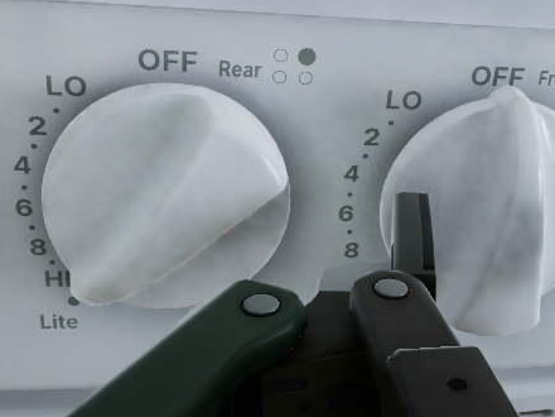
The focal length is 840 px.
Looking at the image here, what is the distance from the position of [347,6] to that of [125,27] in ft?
0.146

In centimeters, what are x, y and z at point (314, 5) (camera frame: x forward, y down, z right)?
(16.9, -4.1, 0.7)

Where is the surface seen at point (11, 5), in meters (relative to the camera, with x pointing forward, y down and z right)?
(0.168, -0.039, -0.051)

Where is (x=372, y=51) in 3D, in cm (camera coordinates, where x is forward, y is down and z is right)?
(17.7, -3.3, 2.0)

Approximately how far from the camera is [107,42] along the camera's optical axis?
0.173 m

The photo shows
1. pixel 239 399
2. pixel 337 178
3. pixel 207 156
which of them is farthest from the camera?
pixel 337 178

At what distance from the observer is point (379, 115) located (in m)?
0.184

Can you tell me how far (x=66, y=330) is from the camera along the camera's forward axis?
0.205 m

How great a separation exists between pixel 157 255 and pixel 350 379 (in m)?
0.058

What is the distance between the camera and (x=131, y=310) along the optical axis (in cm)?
20.3

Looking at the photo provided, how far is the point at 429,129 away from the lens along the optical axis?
0.175 meters

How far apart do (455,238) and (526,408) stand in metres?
0.112

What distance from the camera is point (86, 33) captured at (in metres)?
0.172

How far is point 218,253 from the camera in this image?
0.182 meters

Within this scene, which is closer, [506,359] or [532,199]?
[532,199]

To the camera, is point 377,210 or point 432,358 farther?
point 377,210

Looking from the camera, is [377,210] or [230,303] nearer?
[230,303]

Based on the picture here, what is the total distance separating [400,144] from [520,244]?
0.120 feet

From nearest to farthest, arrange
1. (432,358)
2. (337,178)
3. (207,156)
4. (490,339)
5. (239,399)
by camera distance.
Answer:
(432,358), (239,399), (207,156), (337,178), (490,339)

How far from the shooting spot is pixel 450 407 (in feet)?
0.295

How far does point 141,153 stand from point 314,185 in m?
0.041

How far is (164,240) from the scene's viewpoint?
6.42 inches
